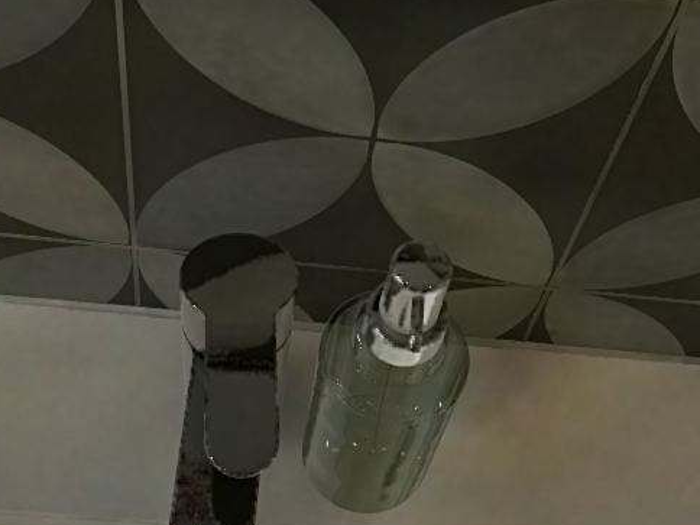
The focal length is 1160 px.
**Question:** the camera and the green soap dispenser at (x=398, y=372) less than 10 in apart?
a. No
b. Yes
**Answer:** a.

**Question:** what is distance between the green soap dispenser at (x=398, y=372) and the faucet handle at (x=235, y=272)
a. 3 in
b. 5 in
**Answer:** a.

**Question:** Give me the range from the camera to the faucet handle at (x=235, y=272).
a. 10 in
b. 40 in
c. 20 in
**Answer:** c.

